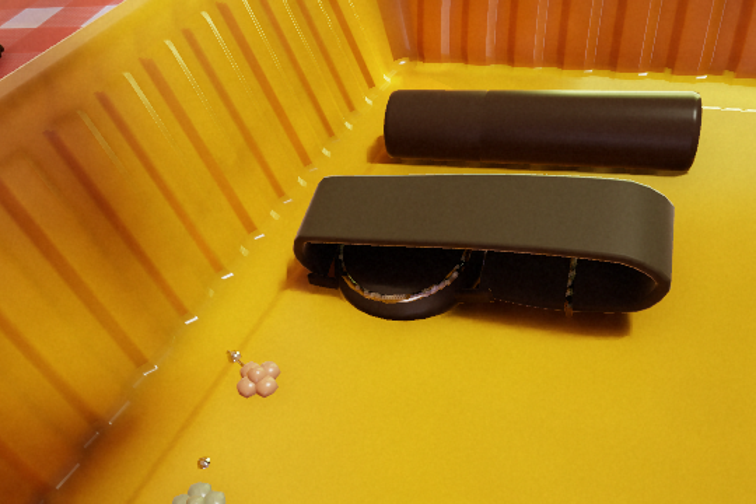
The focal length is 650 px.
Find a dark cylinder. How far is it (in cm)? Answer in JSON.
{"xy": [662, 130], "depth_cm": 14.7}
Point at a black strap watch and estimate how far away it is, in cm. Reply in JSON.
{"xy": [602, 256], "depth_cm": 11.0}
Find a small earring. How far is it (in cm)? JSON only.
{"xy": [255, 378], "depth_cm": 12.6}
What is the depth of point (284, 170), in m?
0.175
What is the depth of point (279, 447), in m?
0.117
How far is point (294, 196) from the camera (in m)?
0.176
